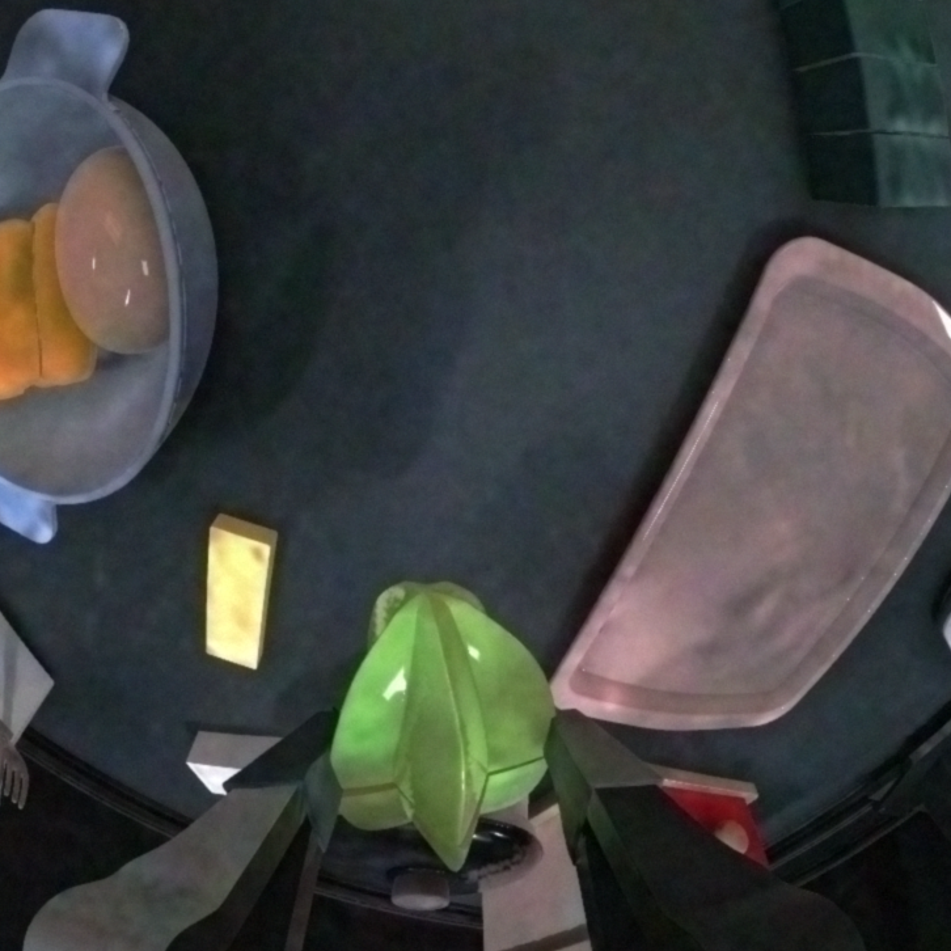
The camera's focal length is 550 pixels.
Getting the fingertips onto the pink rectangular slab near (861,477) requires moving 17 centimetres to the right, 2 centimetres up and 9 centimetres forward.
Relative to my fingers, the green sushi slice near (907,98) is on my right.
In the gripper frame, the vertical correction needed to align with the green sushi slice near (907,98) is 15 centimetres up.
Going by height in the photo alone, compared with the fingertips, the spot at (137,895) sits lower.
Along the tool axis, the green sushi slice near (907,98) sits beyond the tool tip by 3 centimetres.
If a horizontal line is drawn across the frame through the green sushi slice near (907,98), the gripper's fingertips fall below it.
